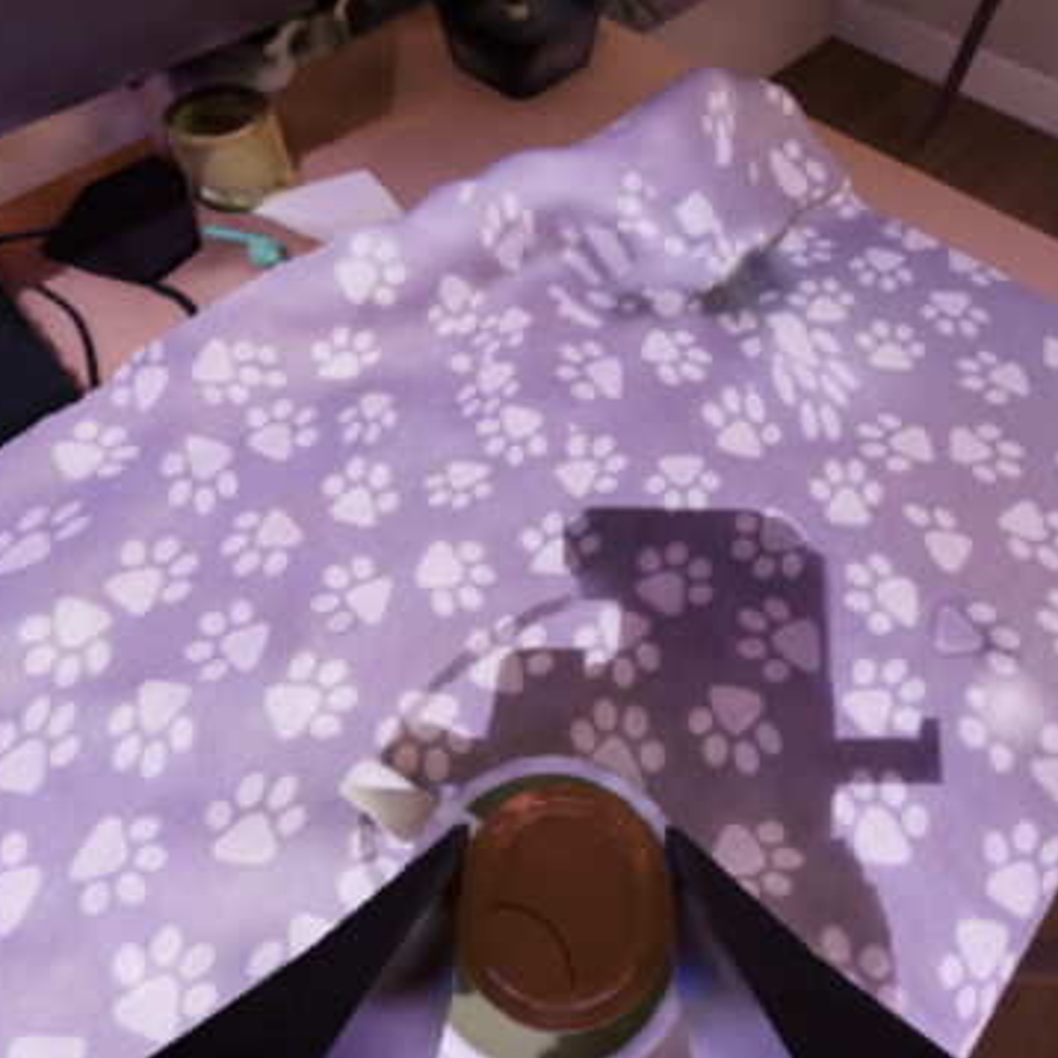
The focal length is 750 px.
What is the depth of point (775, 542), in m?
0.338
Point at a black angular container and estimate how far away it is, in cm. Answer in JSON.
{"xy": [155, 199], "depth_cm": 45.3}
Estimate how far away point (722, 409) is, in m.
0.377
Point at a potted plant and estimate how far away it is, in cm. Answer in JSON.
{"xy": [542, 10], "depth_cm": 52.5}
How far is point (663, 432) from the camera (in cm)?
36.9
